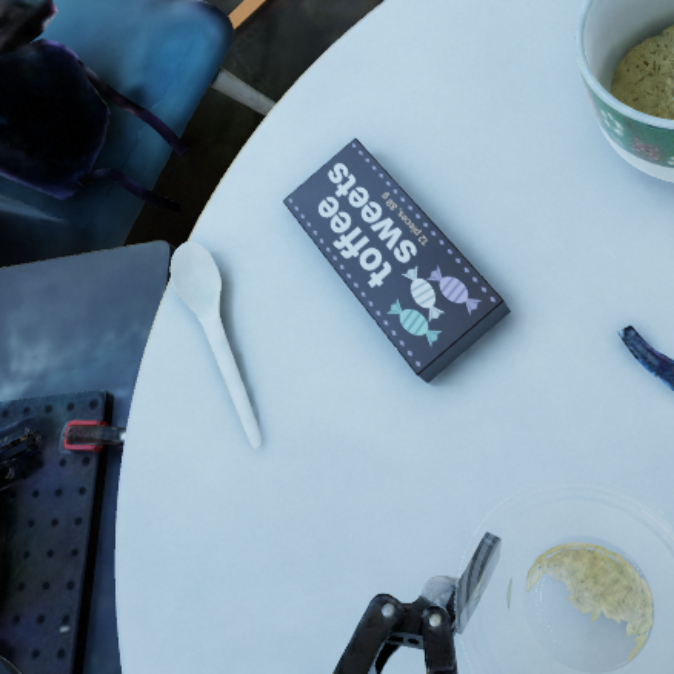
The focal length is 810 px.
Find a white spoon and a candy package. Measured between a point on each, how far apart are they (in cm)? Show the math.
White spoon: pixel (205, 283), depth ≈ 55.1 cm
Candy package: pixel (353, 200), depth ≈ 51.3 cm
Gap in the image plane ≈ 11.4 cm
Depth gap = 55.1 − 51.3 = 3.8 cm
Straight-line distance = √(gap in the image plane² + depth gap²) = √(11.4² + 3.8²) = 12.0 cm
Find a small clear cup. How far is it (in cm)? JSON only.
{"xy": [514, 651], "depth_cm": 33.7}
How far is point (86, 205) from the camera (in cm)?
151.5
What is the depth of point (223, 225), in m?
0.571
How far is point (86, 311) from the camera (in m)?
0.806
